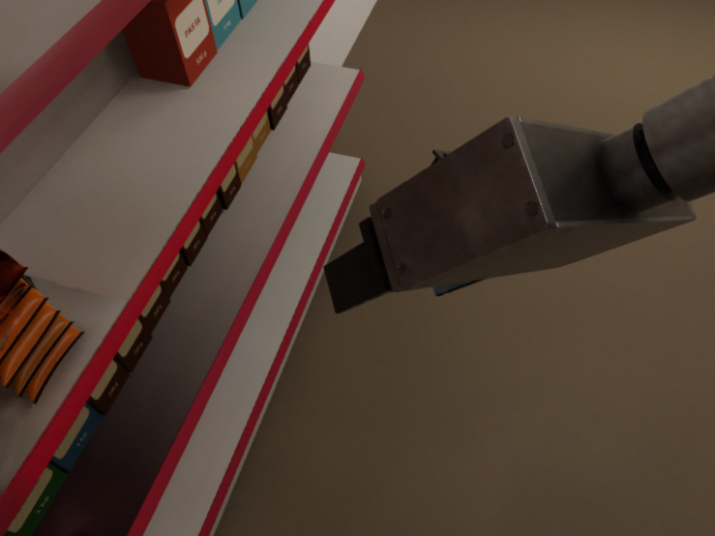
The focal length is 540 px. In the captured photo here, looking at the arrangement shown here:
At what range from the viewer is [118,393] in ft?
3.776

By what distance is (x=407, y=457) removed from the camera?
1583 mm

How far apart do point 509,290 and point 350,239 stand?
2.008 ft

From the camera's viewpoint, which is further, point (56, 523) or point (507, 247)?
point (56, 523)

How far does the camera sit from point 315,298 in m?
1.905

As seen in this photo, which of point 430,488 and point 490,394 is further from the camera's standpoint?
point 490,394

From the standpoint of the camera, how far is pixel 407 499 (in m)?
1.515

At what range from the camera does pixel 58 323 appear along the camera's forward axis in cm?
73.5

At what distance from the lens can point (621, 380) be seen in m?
1.713

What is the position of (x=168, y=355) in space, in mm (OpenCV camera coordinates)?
(-421, 195, 1203)

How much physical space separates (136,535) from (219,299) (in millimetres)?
515

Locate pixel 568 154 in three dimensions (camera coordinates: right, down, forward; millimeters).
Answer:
(84, -45, 214)

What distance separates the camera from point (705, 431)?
161.7 cm

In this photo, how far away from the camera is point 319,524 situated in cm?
148.0

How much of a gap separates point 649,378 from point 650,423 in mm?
149

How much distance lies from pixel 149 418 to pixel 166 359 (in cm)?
13.4

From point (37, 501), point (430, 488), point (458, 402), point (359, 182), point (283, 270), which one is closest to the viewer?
point (37, 501)
